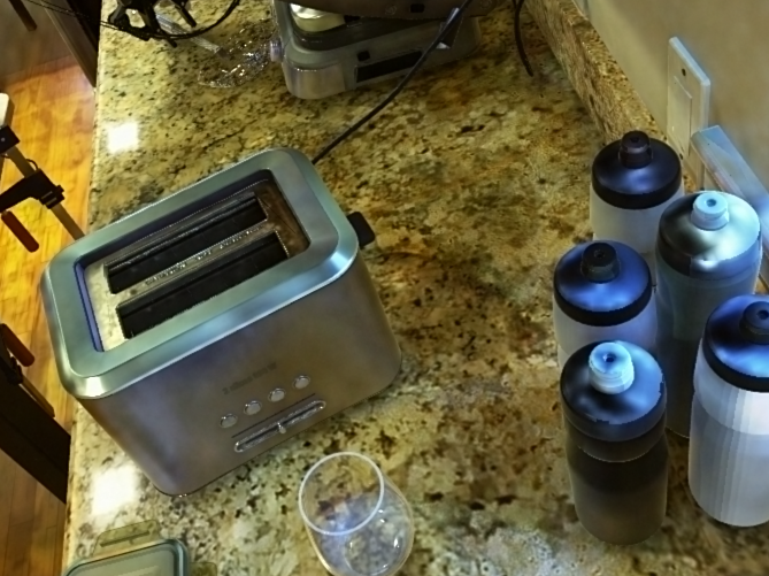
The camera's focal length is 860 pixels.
The real-world width of the silver toaster located at (161,339) is close to 24.7 cm.
